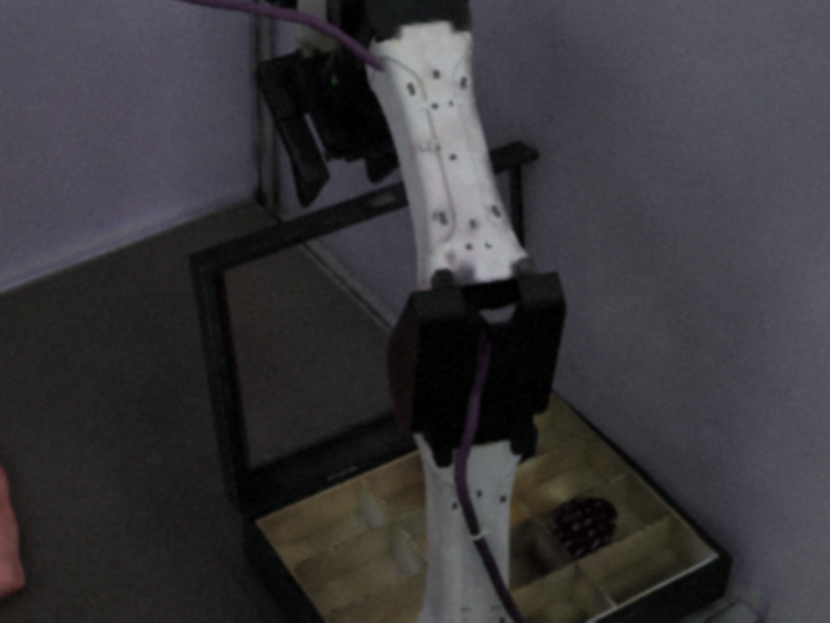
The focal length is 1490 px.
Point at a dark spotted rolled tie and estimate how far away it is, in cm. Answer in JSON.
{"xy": [579, 540], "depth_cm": 126.6}
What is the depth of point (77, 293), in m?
1.61
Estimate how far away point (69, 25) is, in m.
1.53
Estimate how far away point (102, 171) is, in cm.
165.6
